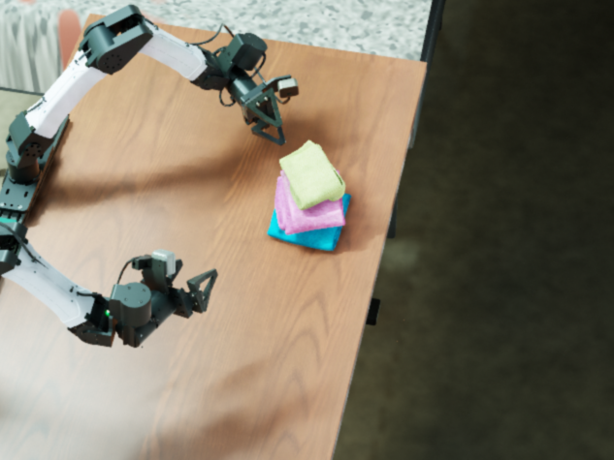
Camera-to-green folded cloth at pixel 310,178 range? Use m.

3.38

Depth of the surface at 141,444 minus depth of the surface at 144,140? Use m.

-0.51

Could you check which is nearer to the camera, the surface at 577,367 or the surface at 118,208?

surface at 118,208

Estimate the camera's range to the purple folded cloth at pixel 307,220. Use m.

3.35

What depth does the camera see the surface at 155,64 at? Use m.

3.75

